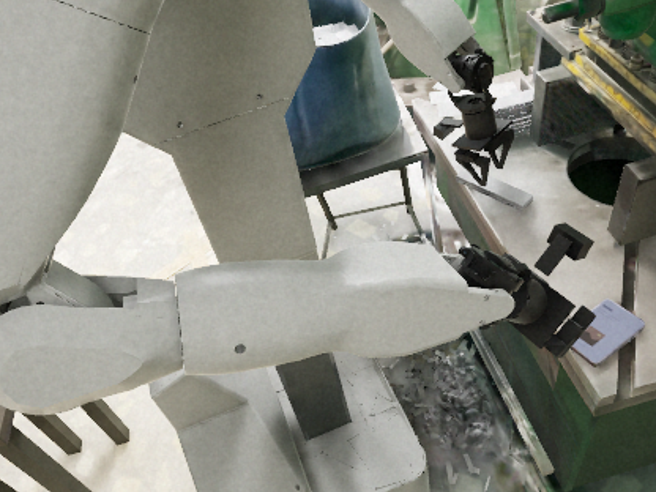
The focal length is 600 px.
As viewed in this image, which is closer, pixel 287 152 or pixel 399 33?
pixel 287 152

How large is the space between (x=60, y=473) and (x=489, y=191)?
1.151m

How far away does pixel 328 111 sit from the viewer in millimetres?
1390

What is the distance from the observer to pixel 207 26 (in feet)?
2.181

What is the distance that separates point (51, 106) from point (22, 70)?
0.095 feet

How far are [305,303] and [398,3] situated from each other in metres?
0.670

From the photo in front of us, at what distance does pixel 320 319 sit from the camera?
554 millimetres

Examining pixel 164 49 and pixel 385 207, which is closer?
pixel 164 49

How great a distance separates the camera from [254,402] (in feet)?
4.284

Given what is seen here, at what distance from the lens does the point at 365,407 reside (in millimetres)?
1490

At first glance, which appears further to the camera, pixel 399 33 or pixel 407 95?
pixel 407 95

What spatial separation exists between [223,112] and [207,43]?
9.3cm

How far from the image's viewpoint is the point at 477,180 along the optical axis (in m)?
1.159

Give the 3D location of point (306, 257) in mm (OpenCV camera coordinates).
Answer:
(-35, 20, 990)

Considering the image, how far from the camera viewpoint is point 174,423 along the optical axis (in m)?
1.241

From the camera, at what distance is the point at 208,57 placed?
2.263 feet

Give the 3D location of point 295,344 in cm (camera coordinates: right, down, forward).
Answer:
(-3.0, 9.1, 55.2)
